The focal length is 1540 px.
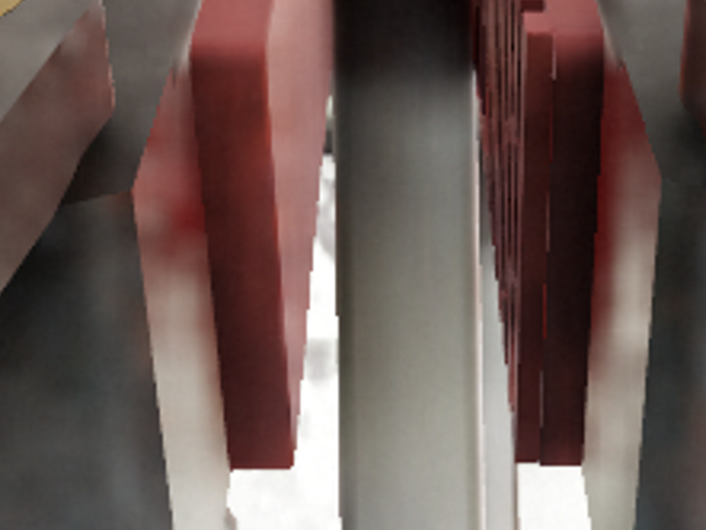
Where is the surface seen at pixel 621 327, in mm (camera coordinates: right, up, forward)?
(10, -2, 56)

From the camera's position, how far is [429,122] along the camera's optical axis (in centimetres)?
10.8

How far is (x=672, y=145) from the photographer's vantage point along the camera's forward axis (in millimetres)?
48

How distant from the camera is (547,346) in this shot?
0.218 ft

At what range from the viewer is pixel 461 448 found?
0.107 m

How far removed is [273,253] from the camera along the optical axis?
6.5 centimetres

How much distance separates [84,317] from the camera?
0.049 m

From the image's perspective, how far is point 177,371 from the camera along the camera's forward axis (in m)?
0.056

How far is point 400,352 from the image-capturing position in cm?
10.7

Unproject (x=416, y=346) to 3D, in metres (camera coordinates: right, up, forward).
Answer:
(0.004, -0.006, 0.107)

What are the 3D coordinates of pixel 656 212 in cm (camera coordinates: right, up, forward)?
(0.9, 0.2, 4.8)

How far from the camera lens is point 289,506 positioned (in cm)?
32.0
